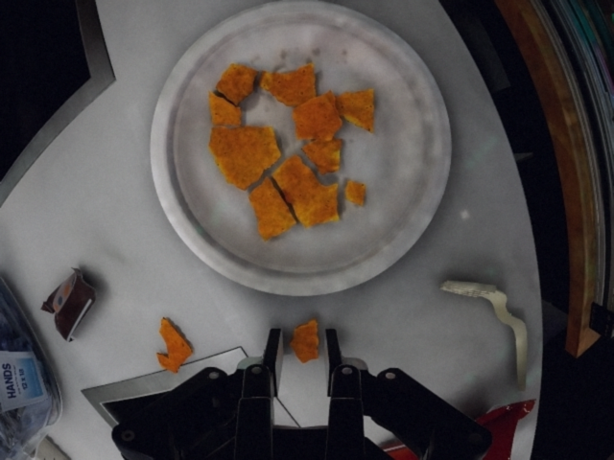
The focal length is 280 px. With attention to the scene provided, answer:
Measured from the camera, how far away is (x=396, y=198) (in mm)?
135

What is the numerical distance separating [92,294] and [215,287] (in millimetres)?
85

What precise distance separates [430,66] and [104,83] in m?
0.196

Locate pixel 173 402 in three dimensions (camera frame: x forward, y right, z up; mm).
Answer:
(87, -52, -67)

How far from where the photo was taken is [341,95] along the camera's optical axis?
0.425 feet

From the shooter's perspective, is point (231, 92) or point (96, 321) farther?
point (96, 321)

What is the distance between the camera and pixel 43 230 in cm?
14.7

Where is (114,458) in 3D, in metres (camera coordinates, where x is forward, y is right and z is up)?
(0.196, -0.221, -0.263)

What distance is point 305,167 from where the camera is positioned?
0.136 m

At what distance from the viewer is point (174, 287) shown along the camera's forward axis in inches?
6.05

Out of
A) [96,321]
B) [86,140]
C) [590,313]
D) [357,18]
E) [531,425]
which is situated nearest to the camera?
[357,18]

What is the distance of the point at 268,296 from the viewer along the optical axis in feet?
0.506

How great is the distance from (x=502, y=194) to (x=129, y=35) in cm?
25.3

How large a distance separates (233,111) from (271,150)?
0.029m

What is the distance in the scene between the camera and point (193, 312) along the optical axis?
157 millimetres

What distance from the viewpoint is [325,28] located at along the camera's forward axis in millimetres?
117

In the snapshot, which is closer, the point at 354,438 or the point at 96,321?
the point at 354,438
